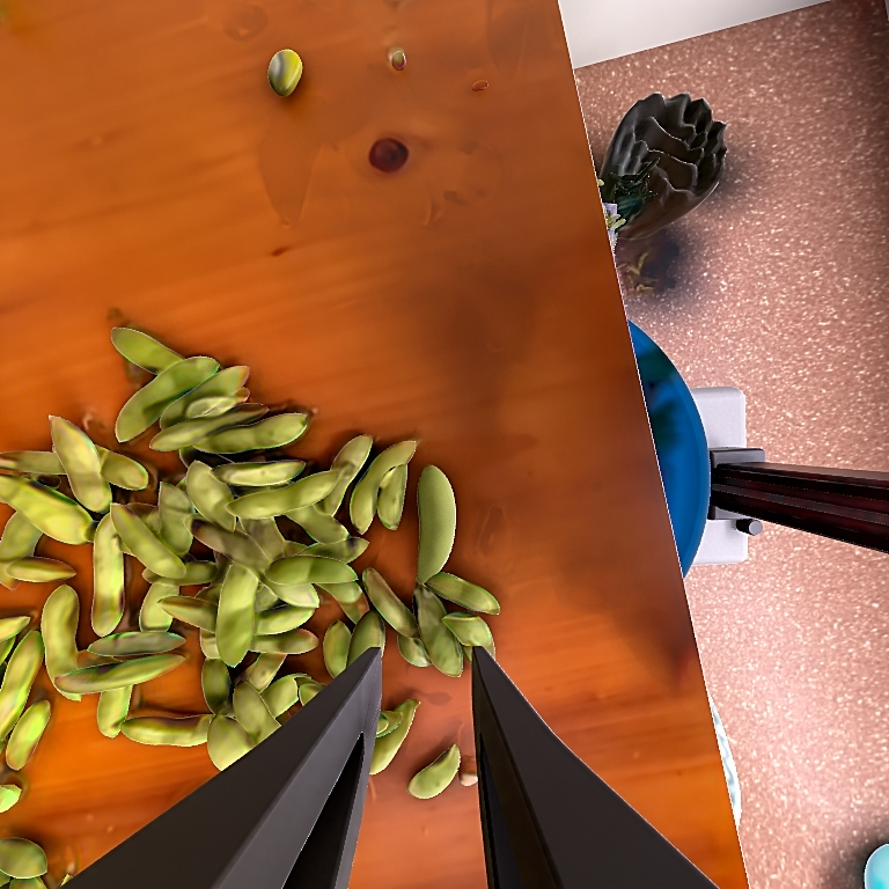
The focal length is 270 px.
Prompt: Next: overall length of the green pod at pixel 439,514. (in m) Answer in a sentence.
Response: I make the green pod at pixel 439,514 about 0.044 m.

Prompt: How wide is the green pod at pixel 439,514 where the fingers would close on it? (in m) Tell me briefly.
Response: Around 0.015 m across.

Prompt: Compute the depth of the green pod at pixel 439,514 in camera coordinates. (in m) Tell me briefly.
Response: Somewhere near 0.107 m.

